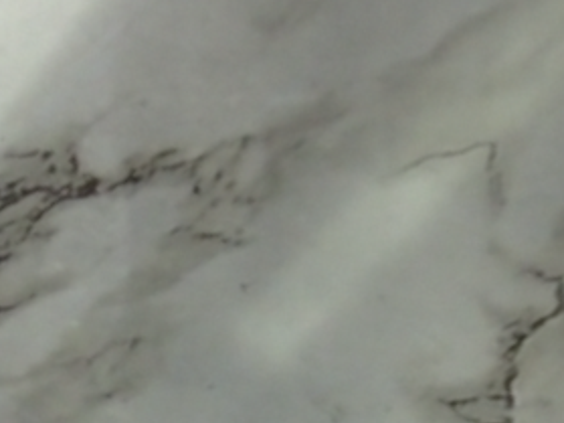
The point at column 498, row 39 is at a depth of 14.8 centimetres.
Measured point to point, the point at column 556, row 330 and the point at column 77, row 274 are 7.8 centimetres apart.
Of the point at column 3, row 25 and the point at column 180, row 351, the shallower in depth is the point at column 3, row 25.
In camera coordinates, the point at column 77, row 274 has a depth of 16.9 centimetres.
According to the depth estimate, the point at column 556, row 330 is 16.9 centimetres from the camera.
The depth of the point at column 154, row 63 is 15.2 centimetres.
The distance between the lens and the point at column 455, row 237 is 16.2 centimetres.
